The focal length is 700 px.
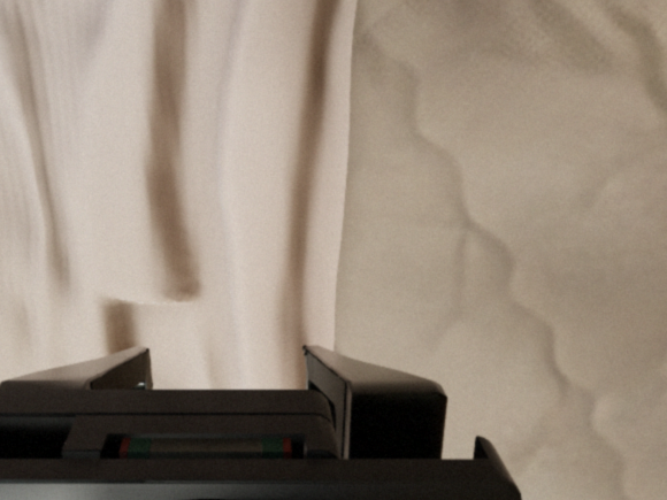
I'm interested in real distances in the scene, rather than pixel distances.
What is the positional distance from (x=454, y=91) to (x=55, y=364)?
0.217 m

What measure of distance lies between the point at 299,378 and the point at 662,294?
0.536 ft

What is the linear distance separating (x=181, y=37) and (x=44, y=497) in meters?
0.195

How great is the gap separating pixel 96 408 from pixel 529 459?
0.957 ft

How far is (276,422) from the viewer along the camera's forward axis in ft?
0.406

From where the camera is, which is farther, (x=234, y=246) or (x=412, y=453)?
(x=234, y=246)

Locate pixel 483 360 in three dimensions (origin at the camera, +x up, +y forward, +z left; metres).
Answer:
(-0.052, 0.339, -0.070)

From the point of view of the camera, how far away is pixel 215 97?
0.898 ft

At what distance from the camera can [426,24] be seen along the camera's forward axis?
0.876 feet

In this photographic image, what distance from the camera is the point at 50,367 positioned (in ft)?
1.046

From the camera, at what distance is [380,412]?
0.460 feet

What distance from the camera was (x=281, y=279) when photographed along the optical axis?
297 millimetres

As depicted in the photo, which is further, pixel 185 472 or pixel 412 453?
pixel 412 453

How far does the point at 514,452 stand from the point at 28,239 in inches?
10.21

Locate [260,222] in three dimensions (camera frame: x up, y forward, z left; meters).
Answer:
(0.011, 0.281, 0.030)

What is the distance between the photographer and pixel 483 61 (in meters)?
0.273

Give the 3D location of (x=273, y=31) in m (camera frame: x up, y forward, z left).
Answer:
(0.077, 0.245, 0.022)

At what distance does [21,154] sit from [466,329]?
213 millimetres

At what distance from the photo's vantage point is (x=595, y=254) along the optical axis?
1.023 ft

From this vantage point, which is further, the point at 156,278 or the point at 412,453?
the point at 156,278

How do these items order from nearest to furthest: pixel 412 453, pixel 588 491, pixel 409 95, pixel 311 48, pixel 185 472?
pixel 185 472
pixel 412 453
pixel 311 48
pixel 409 95
pixel 588 491

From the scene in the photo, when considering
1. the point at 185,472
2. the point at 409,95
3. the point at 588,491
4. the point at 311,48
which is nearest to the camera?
the point at 185,472

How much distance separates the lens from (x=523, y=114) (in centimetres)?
28.3
